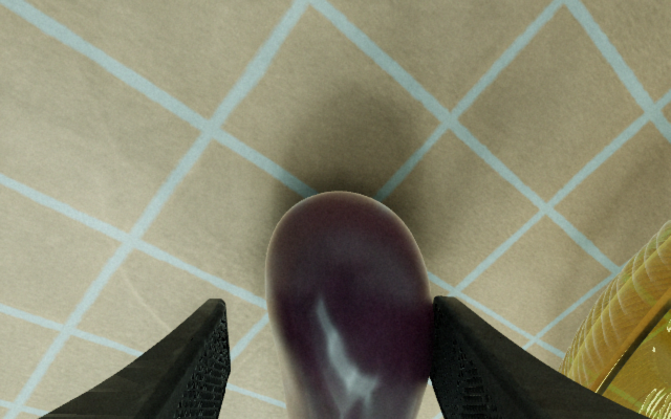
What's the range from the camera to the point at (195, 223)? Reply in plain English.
Maybe 11.6 cm.

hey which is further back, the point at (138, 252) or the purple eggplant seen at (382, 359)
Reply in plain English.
The point at (138, 252).

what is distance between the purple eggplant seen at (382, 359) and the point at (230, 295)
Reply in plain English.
Estimated: 5.8 cm.

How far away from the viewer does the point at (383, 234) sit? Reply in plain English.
Estimated at 9.1 cm.

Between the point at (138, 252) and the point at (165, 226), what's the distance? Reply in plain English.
My estimate is 1.2 cm.

